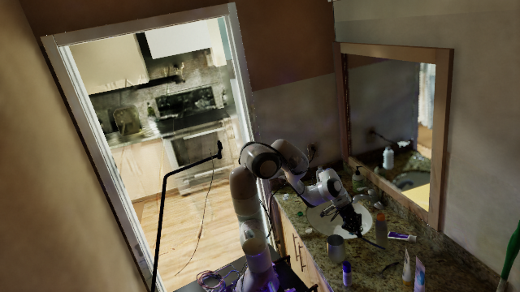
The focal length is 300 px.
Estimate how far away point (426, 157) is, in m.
1.34
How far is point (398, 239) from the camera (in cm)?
147.9
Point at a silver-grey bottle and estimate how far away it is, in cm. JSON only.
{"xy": [383, 229], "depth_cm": 137.5}
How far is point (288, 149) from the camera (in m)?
1.19
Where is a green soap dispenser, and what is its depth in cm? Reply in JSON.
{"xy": [358, 178], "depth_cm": 182.5}
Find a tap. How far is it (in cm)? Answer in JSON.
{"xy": [370, 199], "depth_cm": 173.6}
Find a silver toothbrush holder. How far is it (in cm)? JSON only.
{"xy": [336, 255], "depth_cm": 137.9}
